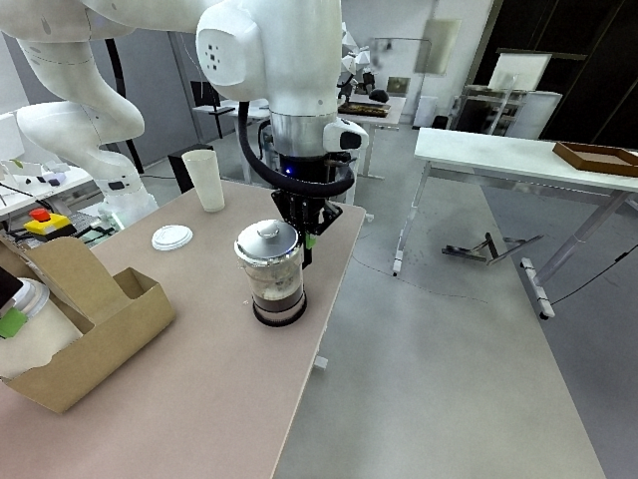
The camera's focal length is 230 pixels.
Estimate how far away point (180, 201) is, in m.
0.744
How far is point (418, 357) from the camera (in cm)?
127.1
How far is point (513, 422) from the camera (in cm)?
105.8
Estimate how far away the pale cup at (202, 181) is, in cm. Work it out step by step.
Physical size ≈ 7.6 cm
Endpoints: (193, 185), (219, 174)
Size in pixels = √((219 − 193)² + (185 − 174)²) = 28 px
Depth = focal length × physical size / size in pixels = 230 × 7.6 / 28 = 62.4 cm
